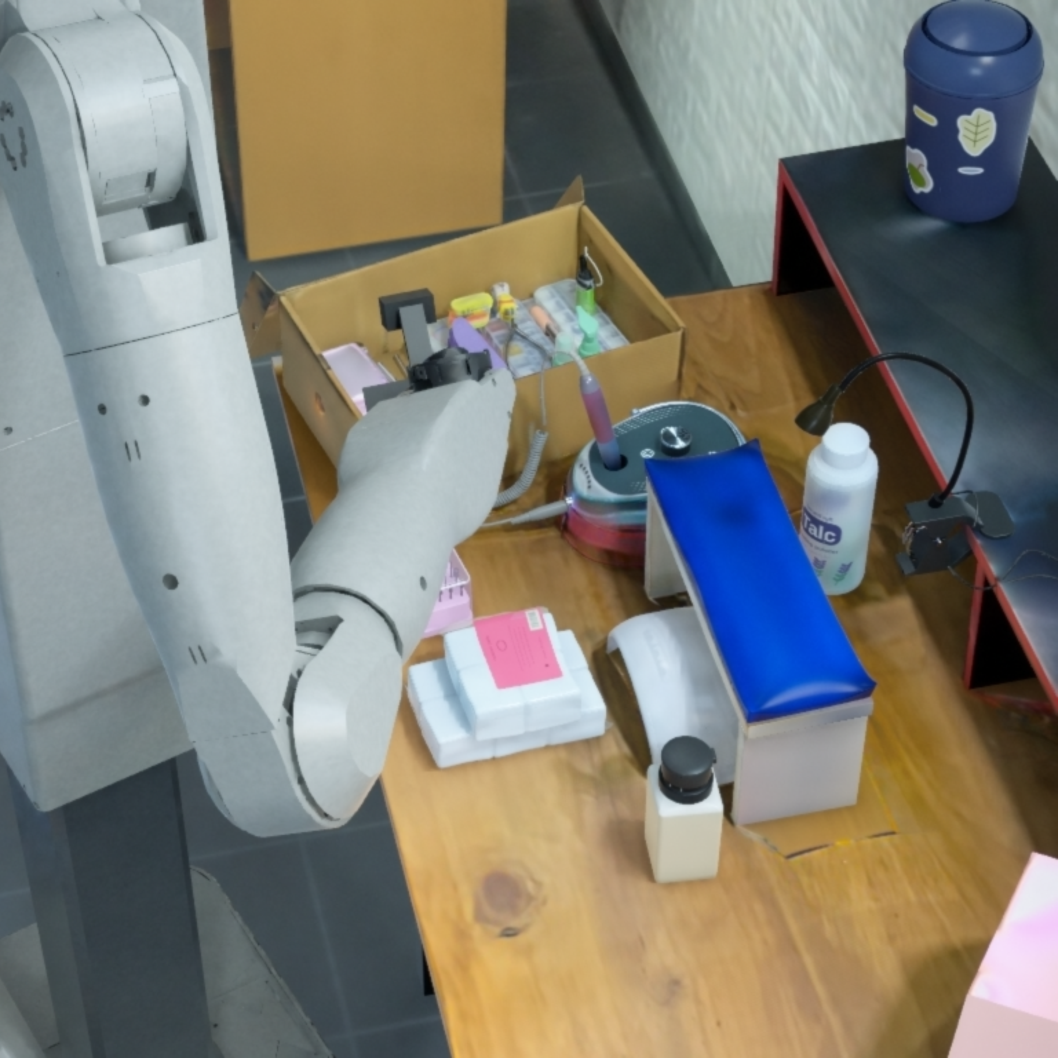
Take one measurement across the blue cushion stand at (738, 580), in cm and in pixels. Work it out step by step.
Actual size ≈ 32.9 cm
Opposite edges: (691, 456), (827, 809)
Size in the image = √((827 - 691)² + (809 - 456)²) = 378 px
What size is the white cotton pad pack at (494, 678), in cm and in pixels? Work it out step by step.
Actual size ≈ 9.8 cm
Opposite edges: (456, 692), (563, 654)
Size in the image = √((563 - 456)² + (692 - 654)²) = 114 px
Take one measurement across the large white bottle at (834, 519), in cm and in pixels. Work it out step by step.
Actual size ≈ 6.0 cm
Opposite edges: (801, 516), (870, 523)
Size in the image = √((870 - 801)² + (523 - 516)²) = 69 px
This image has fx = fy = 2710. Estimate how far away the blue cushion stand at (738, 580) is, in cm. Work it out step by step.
Distance = focal length × actual size / size in the image = 2710 × 32.9 / 378 = 235.9 cm
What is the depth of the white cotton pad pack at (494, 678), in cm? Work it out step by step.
Distance = focal length × actual size / size in the image = 2710 × 9.8 / 114 = 233.0 cm
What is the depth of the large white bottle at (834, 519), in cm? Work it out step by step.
Distance = focal length × actual size / size in the image = 2710 × 6.0 / 69 = 235.7 cm
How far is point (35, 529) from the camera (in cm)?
205.7
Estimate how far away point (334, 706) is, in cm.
173.6
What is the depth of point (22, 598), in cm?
209.6
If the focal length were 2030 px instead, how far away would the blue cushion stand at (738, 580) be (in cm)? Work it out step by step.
Distance = focal length × actual size / size in the image = 2030 × 32.9 / 378 = 176.7 cm
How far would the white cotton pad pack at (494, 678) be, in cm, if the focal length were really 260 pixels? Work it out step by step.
Distance = focal length × actual size / size in the image = 260 × 9.8 / 114 = 22.4 cm
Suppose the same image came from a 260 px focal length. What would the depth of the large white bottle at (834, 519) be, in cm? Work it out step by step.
Distance = focal length × actual size / size in the image = 260 × 6.0 / 69 = 22.6 cm
